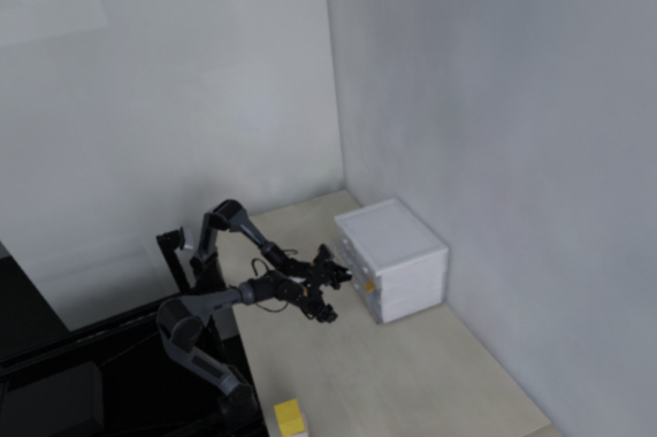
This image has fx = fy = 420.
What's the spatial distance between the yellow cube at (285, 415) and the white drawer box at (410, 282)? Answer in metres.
0.6 m.
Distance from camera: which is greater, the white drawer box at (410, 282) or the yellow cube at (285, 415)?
The white drawer box.
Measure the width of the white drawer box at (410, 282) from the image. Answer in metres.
0.3 m.
